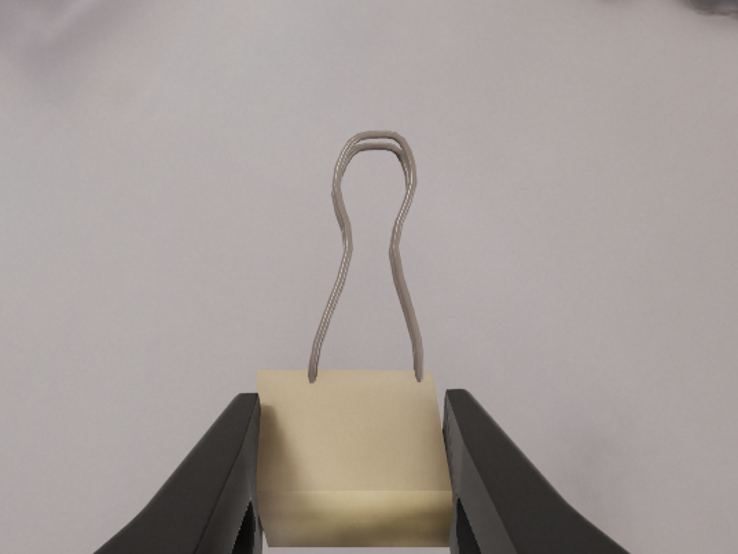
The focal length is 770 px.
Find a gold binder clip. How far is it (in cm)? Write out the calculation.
Position in the image: (363, 432)
Endpoints: (355, 134), (355, 546)
Span in the image = 546 - 134 = 412 px
Actual span ≈ 6.2 cm
Distance from the camera = focal length · actual span / span in the image = 770 · 6.2 / 412 = 11.6 cm
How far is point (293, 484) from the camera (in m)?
0.103
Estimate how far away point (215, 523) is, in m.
0.077
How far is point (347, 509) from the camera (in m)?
0.102
